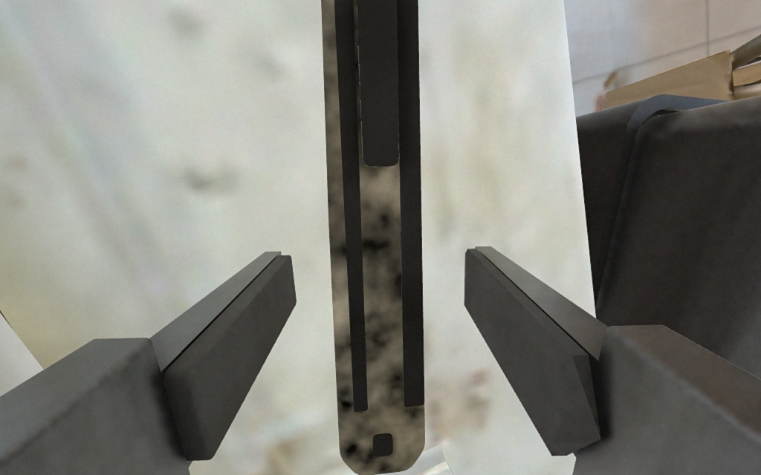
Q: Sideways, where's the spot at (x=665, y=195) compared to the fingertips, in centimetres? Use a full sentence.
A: The horizontal offset in the image from the tool tip to the spot at (x=665, y=195) is 14.2cm to the right.
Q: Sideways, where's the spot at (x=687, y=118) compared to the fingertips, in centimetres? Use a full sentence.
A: The horizontal offset in the image from the tool tip to the spot at (x=687, y=118) is 14.7cm to the right.
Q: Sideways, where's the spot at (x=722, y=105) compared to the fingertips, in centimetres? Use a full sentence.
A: The horizontal offset in the image from the tool tip to the spot at (x=722, y=105) is 15.2cm to the right.
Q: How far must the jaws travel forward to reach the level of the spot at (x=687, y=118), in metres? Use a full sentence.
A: The along-axis distance from the fingertips to the spot at (x=687, y=118) works out to 0.074m.
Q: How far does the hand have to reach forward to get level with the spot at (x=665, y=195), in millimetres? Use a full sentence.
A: The fingertips would draw even with the spot at (x=665, y=195) after a forward move of 69mm.
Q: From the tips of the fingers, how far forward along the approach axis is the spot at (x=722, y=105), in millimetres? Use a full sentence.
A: The approach depth from the fingertips to the spot at (x=722, y=105) is about 65mm.
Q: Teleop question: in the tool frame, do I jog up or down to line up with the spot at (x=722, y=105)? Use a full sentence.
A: In the tool frame, the vertical direction toward the spot at (x=722, y=105) is up.
